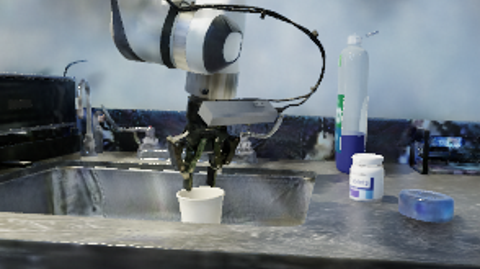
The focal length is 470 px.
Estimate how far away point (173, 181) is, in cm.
94.5
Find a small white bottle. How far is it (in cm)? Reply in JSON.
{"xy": [363, 180], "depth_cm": 66.1}
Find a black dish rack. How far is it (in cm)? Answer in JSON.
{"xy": [5, 124], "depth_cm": 82.8}
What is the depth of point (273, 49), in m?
1.057
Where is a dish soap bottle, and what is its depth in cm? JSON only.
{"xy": [348, 111], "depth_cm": 87.2}
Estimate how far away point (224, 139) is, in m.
0.854
